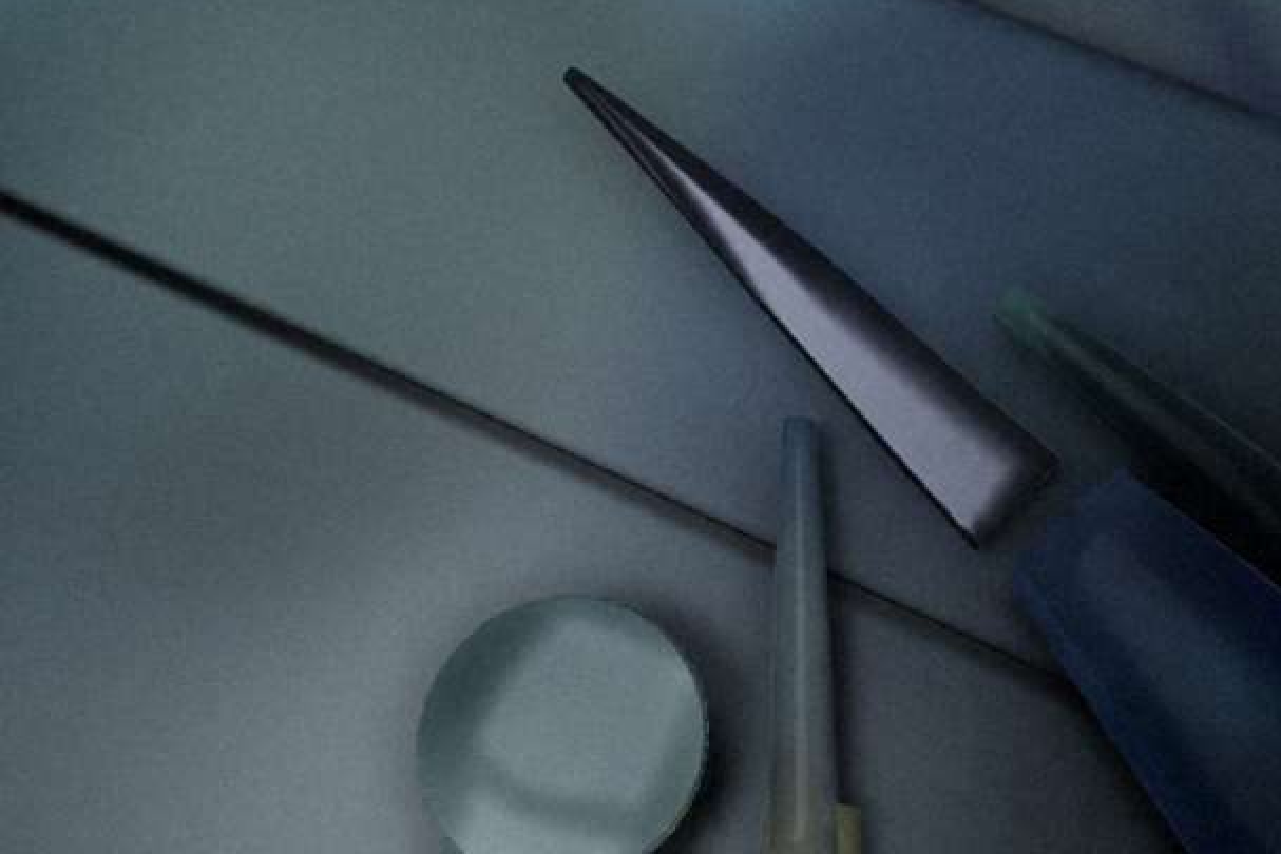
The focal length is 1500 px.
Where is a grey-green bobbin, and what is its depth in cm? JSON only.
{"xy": [513, 728], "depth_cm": 10.1}
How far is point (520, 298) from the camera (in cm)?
12.5
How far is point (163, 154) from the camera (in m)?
0.130
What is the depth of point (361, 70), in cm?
13.4
